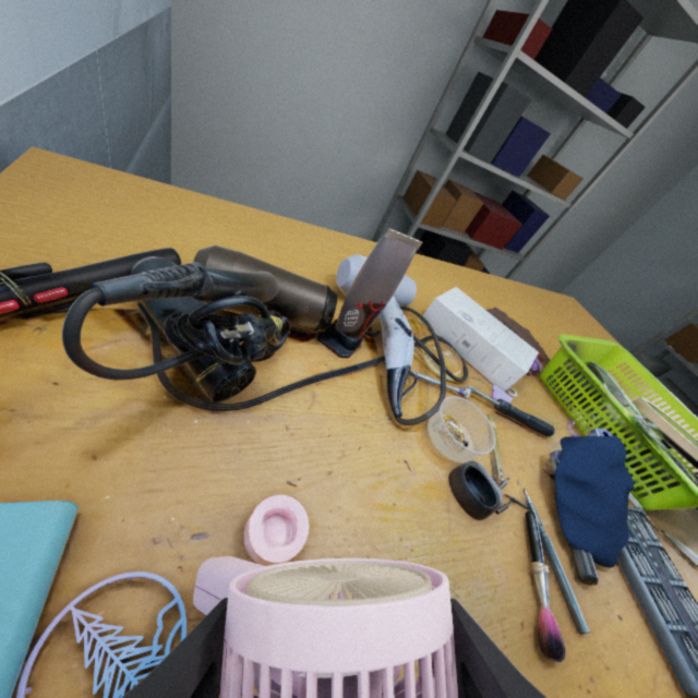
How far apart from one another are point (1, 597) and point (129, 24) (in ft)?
4.309

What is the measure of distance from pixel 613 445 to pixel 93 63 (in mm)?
1145

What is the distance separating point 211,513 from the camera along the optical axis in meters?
0.223

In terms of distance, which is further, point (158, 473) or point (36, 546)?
point (158, 473)

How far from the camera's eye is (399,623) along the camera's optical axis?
77mm

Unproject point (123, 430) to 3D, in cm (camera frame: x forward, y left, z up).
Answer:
(23.7, 17.0, -6.2)

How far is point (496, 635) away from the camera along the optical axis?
24.2cm

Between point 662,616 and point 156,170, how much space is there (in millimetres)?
1949

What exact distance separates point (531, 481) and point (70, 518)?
42.0cm

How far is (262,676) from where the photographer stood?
74 mm

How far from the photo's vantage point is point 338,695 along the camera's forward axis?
0.226ft

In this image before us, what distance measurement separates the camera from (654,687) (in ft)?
0.861

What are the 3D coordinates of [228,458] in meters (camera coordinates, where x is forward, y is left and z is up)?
(0.252, 0.097, -0.088)

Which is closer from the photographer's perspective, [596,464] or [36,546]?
[36,546]

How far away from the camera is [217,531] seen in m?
0.218

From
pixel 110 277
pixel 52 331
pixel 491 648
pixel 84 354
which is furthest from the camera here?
pixel 110 277

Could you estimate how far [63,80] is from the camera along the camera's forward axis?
554mm
